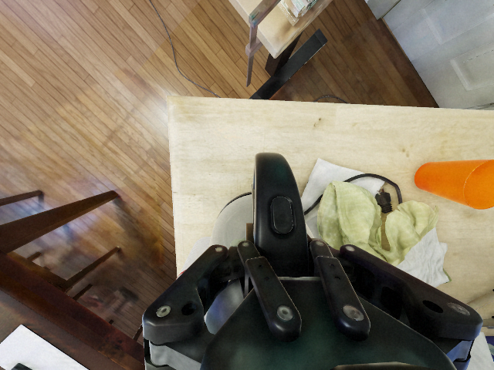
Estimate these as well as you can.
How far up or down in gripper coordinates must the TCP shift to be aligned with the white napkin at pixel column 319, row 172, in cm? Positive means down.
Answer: -4.3
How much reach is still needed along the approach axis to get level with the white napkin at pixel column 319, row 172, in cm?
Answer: 13.6
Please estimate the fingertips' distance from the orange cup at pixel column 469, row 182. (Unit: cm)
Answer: 38.7
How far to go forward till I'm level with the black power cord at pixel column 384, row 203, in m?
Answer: 0.144
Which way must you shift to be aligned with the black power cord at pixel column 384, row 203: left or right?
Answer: right
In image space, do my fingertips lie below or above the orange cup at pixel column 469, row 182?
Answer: below
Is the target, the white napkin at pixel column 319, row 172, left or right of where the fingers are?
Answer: right
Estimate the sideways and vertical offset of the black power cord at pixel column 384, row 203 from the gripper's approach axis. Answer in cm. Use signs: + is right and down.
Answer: (24.1, 1.7)
